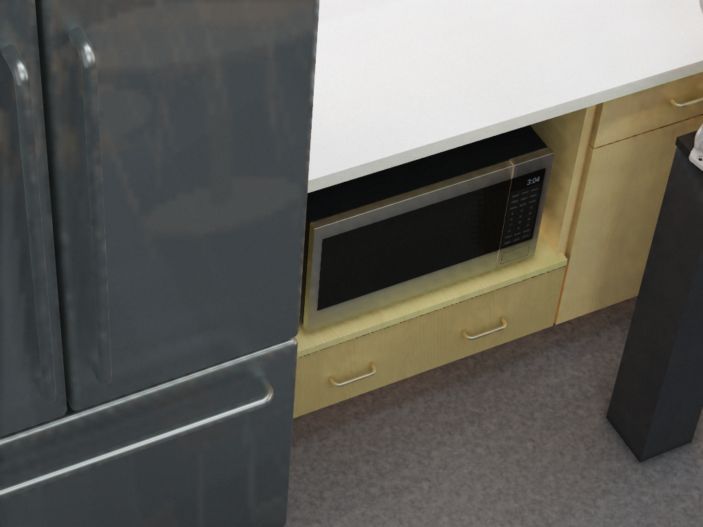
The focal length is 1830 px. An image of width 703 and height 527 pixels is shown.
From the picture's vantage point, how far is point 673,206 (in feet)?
11.899

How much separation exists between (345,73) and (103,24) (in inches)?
40.22

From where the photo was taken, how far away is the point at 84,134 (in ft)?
9.102

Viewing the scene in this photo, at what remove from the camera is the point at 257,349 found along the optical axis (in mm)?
3374

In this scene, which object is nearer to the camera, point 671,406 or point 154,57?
point 154,57

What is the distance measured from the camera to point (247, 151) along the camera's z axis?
2.972 m

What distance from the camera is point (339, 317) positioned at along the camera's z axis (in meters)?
3.822

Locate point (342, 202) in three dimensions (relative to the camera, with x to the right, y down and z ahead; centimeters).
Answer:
(-1.7, -12.1, 364.3)

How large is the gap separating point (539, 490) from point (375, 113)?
988 mm

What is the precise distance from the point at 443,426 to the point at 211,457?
2.500 feet

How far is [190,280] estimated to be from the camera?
3126mm

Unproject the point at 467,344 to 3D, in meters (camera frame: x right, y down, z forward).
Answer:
(0.258, 0.181, 4.067)

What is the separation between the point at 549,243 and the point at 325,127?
0.763 metres

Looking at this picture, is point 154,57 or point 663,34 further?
point 663,34

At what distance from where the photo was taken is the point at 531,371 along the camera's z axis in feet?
13.909

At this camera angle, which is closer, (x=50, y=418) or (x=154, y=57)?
(x=154, y=57)

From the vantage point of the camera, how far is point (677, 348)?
380.4cm

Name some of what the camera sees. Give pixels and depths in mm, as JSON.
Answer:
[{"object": "drawer", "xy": [474, 329], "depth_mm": 4039}]
